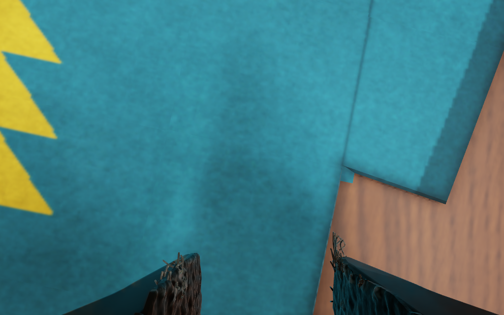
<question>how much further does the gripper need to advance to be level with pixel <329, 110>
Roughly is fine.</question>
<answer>3 in</answer>
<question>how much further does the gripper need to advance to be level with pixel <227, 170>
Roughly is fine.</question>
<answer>3 in</answer>
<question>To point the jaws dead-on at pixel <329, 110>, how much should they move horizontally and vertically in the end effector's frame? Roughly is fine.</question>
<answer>right 1 in; up 1 in</answer>
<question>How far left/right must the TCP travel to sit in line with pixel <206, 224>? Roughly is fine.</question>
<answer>left 1 in</answer>
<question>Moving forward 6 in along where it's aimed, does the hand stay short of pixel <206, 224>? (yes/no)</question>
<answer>no</answer>
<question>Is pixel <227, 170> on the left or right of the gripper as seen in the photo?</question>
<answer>left</answer>
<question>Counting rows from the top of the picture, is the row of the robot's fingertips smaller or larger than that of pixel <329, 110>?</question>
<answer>larger</answer>
